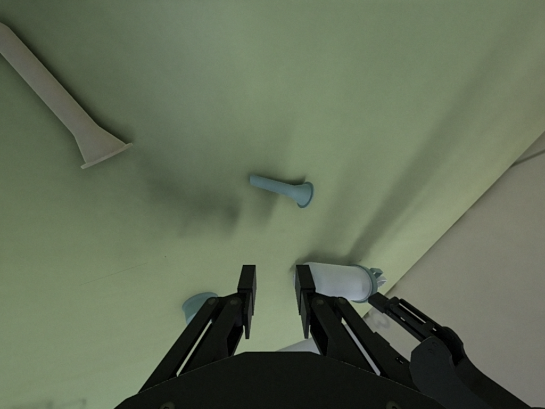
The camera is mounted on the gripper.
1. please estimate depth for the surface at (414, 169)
About 21.0 cm
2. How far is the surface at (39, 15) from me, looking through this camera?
About 6.5 cm
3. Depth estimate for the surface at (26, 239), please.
About 10.1 cm
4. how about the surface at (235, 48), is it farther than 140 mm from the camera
No
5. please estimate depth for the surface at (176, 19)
About 7.7 cm
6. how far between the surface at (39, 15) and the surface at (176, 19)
About 4.4 cm
